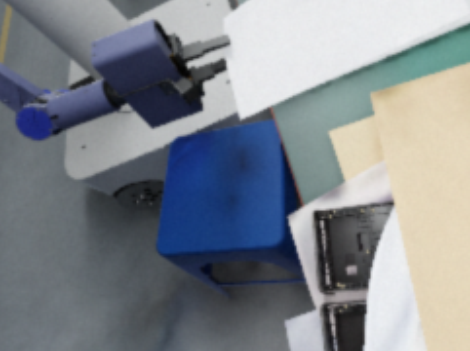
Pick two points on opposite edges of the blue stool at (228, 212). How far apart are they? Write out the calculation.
Physical size ≈ 28.3 cm
Edges: (158, 225), (296, 200)
Size in pixels = √((296 − 158)² + (225 − 200)²) = 140 px
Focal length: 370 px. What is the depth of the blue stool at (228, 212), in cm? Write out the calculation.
Distance from the camera = focal length × physical size ÷ size in pixels = 370 × 28.3 ÷ 140 = 74.8 cm
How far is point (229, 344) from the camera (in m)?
0.985
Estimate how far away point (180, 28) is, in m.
1.133
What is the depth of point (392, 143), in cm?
32.0
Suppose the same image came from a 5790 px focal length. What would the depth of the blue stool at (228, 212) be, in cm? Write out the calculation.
Distance from the camera = focal length × physical size ÷ size in pixels = 5790 × 28.3 ÷ 140 = 1170.4 cm
